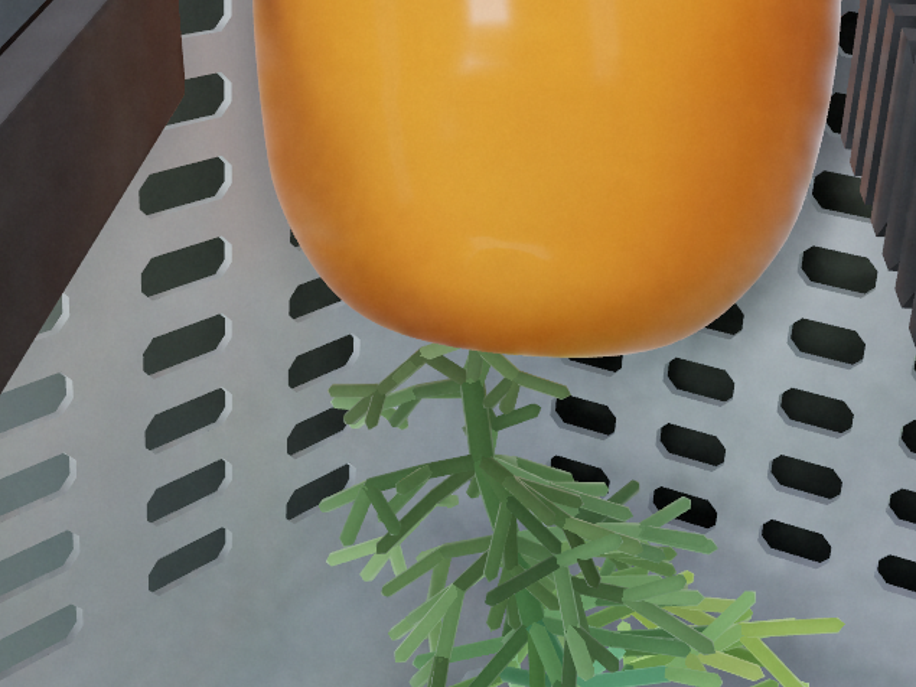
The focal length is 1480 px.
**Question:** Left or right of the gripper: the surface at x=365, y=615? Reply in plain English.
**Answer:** Left, I think.

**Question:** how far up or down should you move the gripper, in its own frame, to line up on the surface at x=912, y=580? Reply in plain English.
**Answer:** You need 6.5 centimeters down.

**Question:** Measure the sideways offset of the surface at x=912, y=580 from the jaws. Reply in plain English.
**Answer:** Approximately 3.8 centimeters to the right.

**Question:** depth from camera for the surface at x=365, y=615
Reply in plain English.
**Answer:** Depth: 15.2 centimeters.

